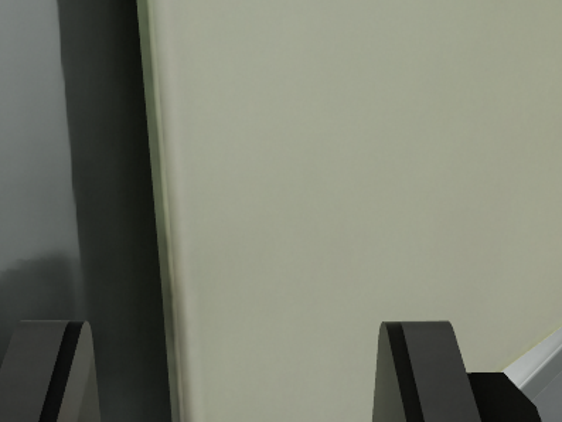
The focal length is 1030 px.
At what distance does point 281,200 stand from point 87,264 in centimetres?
2.7

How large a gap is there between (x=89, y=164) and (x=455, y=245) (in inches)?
2.72

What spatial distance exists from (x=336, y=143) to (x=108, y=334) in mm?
41

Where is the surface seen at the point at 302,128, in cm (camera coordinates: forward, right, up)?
(13.3, 0.3, 1.1)

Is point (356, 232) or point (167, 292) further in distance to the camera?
point (356, 232)

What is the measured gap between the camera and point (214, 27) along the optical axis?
0.116 m

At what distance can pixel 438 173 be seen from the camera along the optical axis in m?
0.159

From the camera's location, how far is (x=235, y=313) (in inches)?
5.41

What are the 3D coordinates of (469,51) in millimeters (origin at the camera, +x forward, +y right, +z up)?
(153, 28, 24)

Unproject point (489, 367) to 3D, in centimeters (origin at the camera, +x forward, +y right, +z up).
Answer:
(19.6, 3.9, -2.9)

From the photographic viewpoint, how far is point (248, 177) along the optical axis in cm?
12.9

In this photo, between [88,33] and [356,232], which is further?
[356,232]

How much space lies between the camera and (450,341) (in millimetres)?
101

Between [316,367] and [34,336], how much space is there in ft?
0.208

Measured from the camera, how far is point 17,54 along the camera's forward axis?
4.49 inches

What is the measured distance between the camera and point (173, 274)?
0.414 feet

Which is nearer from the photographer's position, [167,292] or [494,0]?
[167,292]

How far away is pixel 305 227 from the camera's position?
14.1 cm

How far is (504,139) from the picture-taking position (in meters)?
0.170

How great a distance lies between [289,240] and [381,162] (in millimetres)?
19
